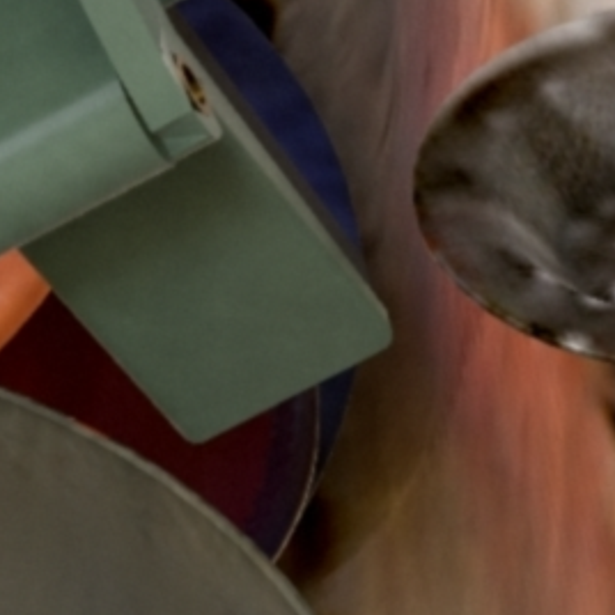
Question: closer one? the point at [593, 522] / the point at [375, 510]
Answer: The point at [593, 522]

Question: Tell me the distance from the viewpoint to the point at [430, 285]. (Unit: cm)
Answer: About 64.4 centimetres

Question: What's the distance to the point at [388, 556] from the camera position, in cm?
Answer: About 64.1 centimetres

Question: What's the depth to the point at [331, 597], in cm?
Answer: About 64.5 centimetres

